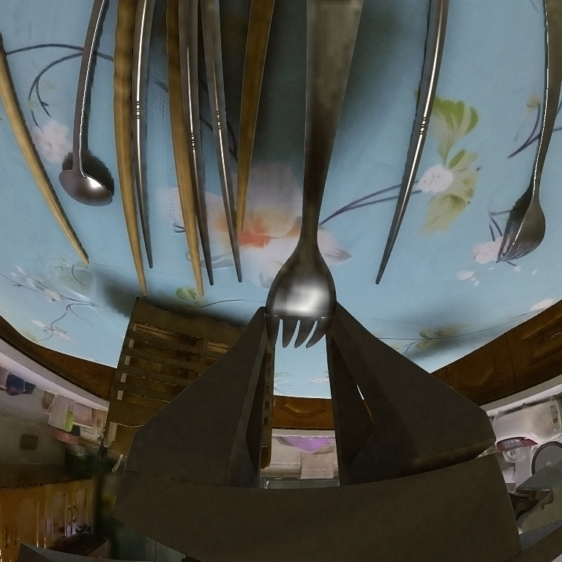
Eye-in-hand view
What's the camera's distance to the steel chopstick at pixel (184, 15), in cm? Depth: 6.2cm.
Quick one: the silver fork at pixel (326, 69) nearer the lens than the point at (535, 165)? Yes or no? Yes.
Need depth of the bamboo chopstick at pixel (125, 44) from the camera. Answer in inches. About 2.8in from the camera.
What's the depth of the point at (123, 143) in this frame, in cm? Around 10.9cm.
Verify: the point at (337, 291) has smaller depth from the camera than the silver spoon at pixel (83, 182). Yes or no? No.
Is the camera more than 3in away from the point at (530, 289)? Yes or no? Yes.
